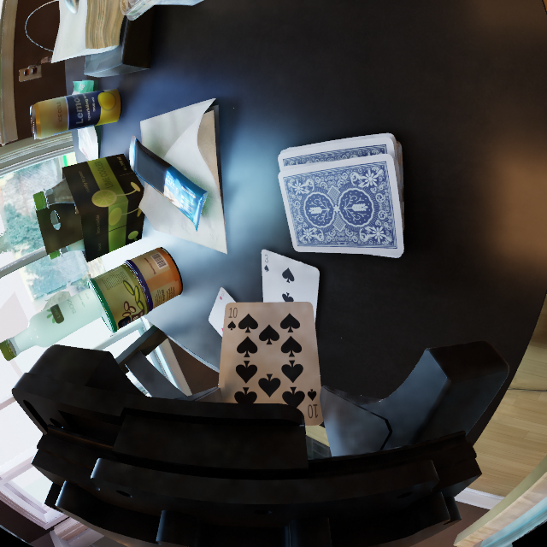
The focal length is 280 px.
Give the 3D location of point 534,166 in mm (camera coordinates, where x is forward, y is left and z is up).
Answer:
(95, -140, 57)

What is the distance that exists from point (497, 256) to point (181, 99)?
1.034 feet

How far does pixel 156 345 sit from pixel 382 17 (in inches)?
28.46

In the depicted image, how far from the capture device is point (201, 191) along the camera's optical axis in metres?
0.261

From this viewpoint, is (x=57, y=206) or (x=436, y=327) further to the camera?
(x=57, y=206)

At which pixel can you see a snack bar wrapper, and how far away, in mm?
(145, 164), 279 mm

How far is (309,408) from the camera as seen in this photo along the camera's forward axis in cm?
15.1

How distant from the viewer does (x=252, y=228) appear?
0.258 m

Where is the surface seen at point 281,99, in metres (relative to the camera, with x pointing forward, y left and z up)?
(0.181, -0.006, 0.130)

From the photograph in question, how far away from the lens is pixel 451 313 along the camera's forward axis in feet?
0.534

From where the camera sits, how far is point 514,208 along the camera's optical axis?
112 millimetres

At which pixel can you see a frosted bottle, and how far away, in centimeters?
(45, 324), 27.4 centimeters

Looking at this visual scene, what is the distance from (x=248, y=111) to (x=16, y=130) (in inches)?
52.27

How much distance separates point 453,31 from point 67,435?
221 millimetres

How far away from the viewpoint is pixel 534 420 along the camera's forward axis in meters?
0.683

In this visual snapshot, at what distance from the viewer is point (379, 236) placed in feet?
0.548

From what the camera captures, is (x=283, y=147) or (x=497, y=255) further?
(x=283, y=147)

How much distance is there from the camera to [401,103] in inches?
5.18

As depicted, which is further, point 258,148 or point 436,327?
point 258,148
